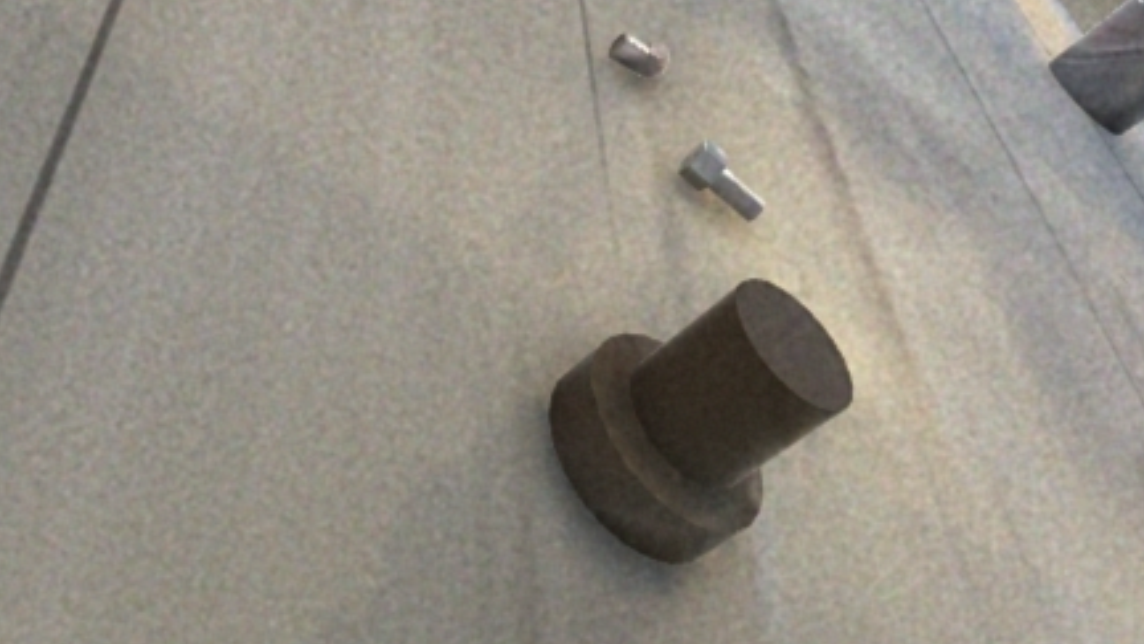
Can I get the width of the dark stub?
0.034 meters
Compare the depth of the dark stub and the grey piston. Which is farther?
the grey piston
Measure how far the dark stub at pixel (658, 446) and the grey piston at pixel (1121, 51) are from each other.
0.540 meters
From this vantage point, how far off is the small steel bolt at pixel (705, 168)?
0.301 meters
